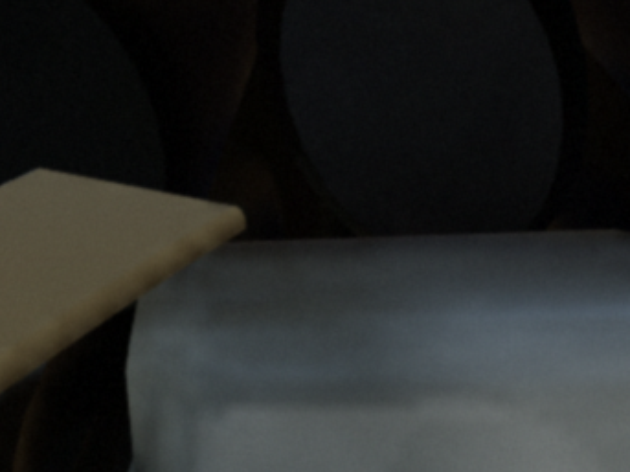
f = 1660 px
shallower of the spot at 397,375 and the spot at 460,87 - The spot at 397,375
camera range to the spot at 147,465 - 17 centimeters
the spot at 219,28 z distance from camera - 32 centimeters
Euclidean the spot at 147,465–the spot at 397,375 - 3 centimeters
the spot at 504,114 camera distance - 24 centimeters
